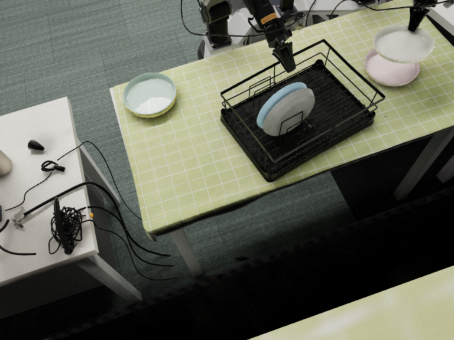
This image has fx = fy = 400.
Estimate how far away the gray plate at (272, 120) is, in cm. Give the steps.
Physical size ≈ 17.3 cm
Edges: (263, 128), (314, 95)
Size in the image = √((314 − 263)² + (128 − 95)²) = 61 px
Depth = focal length × physical size / size in the image = 400 × 17.3 / 61 = 113.4 cm
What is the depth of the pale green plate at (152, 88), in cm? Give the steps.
Physical size ≈ 18.2 cm
Edges: (122, 94), (176, 94)
Size in the image = 176 − 122 = 54 px
Depth = focal length × physical size / size in the image = 400 × 18.2 / 54 = 134.8 cm
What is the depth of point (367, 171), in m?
2.02
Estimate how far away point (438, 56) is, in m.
1.39
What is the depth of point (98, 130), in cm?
225.9
